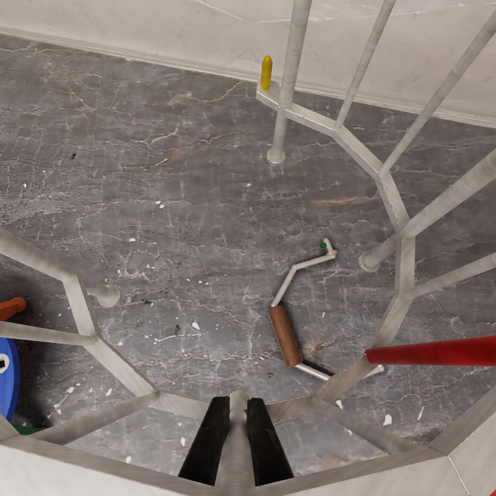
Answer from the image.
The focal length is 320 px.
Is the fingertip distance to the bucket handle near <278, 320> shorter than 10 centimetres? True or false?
False
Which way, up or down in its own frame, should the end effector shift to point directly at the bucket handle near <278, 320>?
Down
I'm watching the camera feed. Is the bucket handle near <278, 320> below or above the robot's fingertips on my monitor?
Above
